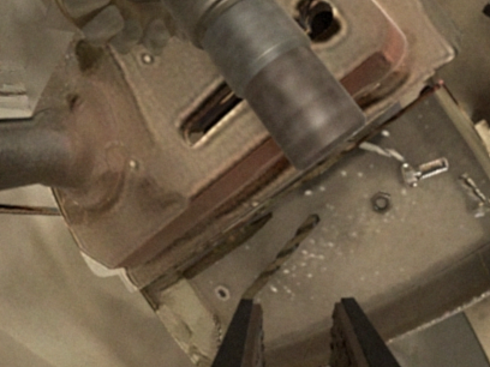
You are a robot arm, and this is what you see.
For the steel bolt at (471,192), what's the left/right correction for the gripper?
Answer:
I'd say 13.3 cm to the right.
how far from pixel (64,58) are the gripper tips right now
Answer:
It's 26.3 cm.
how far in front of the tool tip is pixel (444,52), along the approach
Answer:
Pixel (444,52): 7.5 cm.
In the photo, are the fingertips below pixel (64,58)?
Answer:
Yes.
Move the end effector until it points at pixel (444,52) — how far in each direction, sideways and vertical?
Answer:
Translate 8.8 cm to the right and 11.3 cm up.
